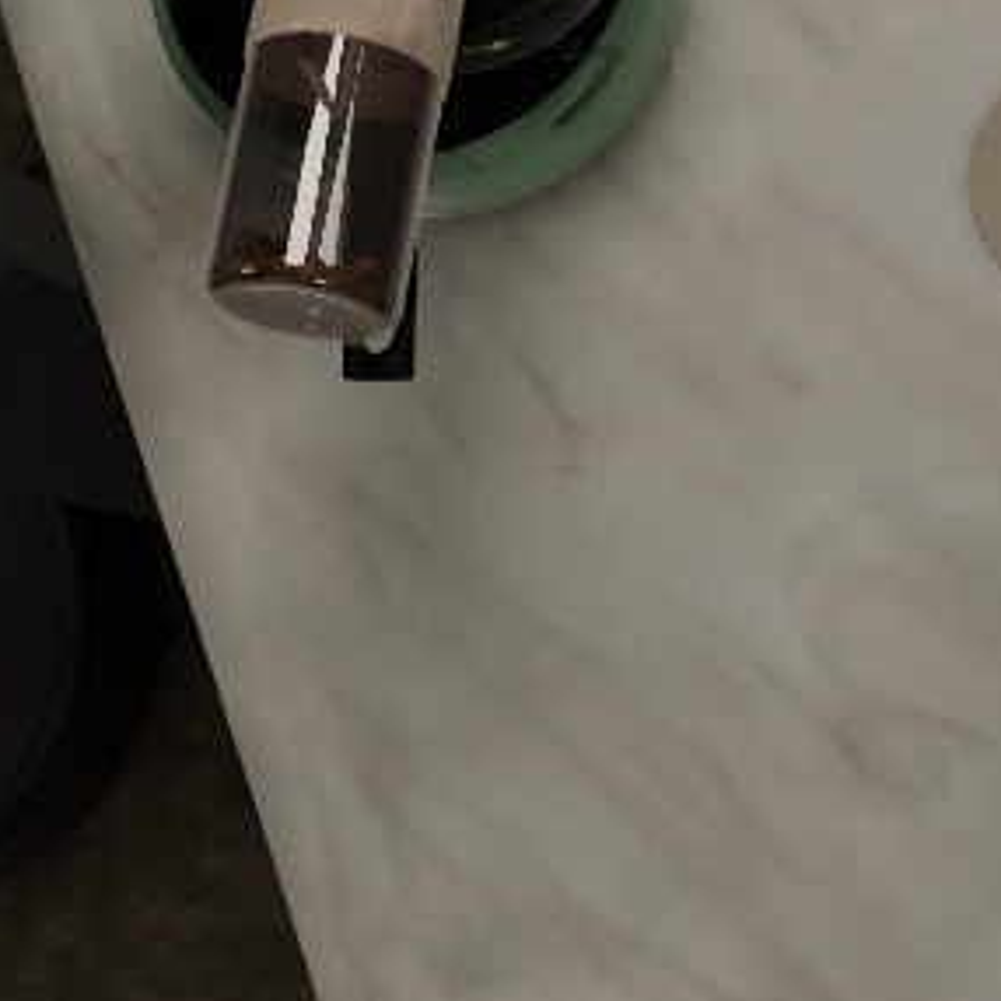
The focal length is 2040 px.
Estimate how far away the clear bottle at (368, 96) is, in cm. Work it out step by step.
Physical span: about 7.6 cm
Edge pixels: (245, 72), (440, 111)
Span in pixels = sqrt((440 - 245)^2 + (111 - 72)^2) = 199 px
Depth = focal length * physical span / span in pixels = 2040 * 7.6 / 199 = 77.9 cm
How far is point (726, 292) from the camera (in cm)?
102.3
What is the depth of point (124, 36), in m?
1.092
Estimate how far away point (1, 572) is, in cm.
156.6
